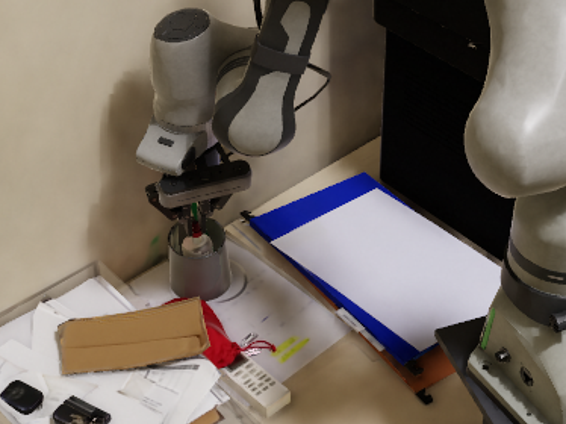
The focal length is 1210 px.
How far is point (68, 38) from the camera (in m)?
1.511
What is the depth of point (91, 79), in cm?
157.0
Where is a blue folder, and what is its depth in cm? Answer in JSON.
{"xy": [306, 214], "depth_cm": 185.9}
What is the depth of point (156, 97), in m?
1.528
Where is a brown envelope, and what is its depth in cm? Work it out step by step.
Pixel: (109, 335)
Endpoints: (62, 350), (205, 325)
Apparent size = √((205 − 62)² + (350 − 325)²) = 145 px
True size ≈ 19.6 cm
Distance = focal length × true size ÷ apparent size = 1210 × 19.6 ÷ 145 = 163.6 cm
